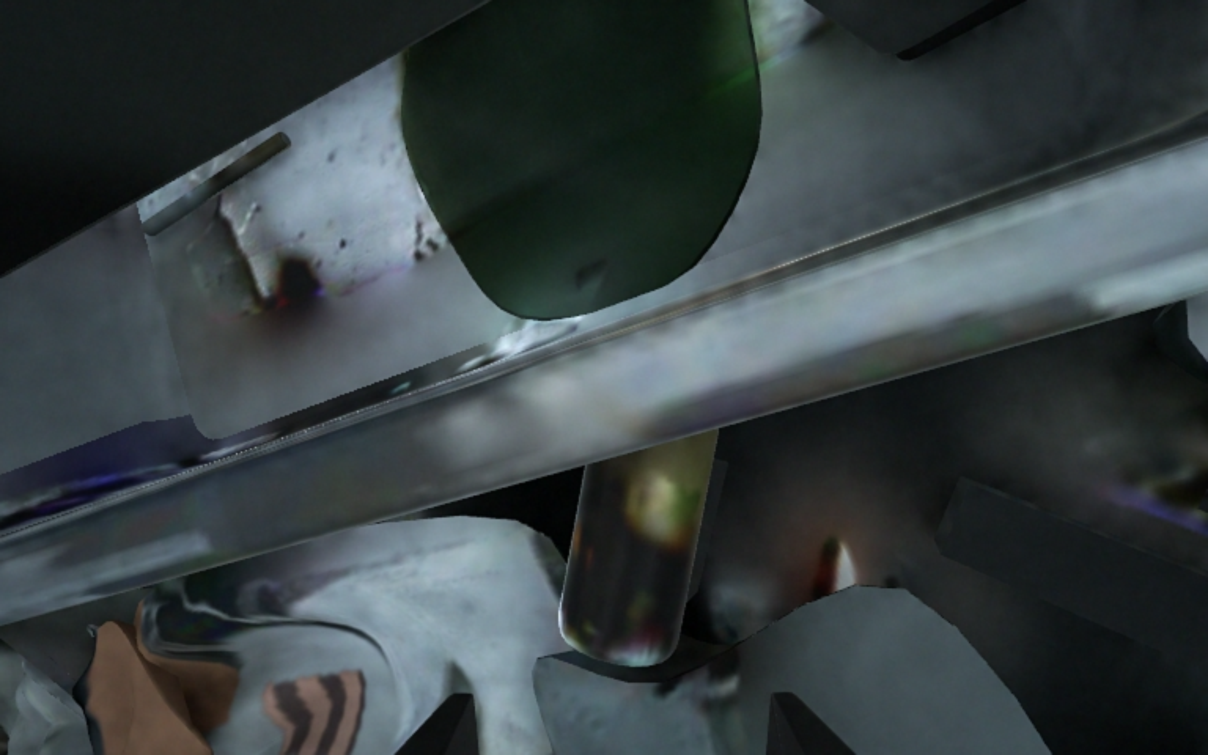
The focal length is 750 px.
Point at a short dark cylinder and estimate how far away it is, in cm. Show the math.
Position in the image: (650, 497)
Edge pixels: (574, 528), (694, 551)
Apparent size = √((694 − 574)² + (551 − 528)²) = 122 px
Actual size ≈ 2.2 cm
Depth = focal length × actual size / apparent size = 750 × 2.2 / 122 = 13.5 cm
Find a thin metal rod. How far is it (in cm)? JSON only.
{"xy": [269, 151], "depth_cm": 24.2}
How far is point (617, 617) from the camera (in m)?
0.13
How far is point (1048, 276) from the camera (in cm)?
6.6
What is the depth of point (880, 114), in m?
0.18
